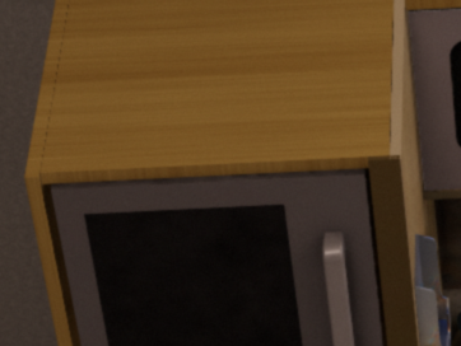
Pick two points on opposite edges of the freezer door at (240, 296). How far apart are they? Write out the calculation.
Real span ≈ 25.2 cm
Edge pixels: (72, 305), (377, 290)
Span in the image = √((377 − 72)² + (305 − 290)²) = 305 px
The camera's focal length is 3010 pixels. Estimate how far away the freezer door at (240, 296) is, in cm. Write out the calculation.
Distance from the camera = focal length × real span ÷ span in the image = 3010 × 25.2 ÷ 305 = 248.7 cm
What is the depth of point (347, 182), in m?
2.41
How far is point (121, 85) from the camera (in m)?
2.48
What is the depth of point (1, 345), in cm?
311.6
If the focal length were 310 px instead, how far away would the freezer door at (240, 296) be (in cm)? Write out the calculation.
Distance from the camera = focal length × real span ÷ span in the image = 310 × 25.2 ÷ 305 = 25.6 cm
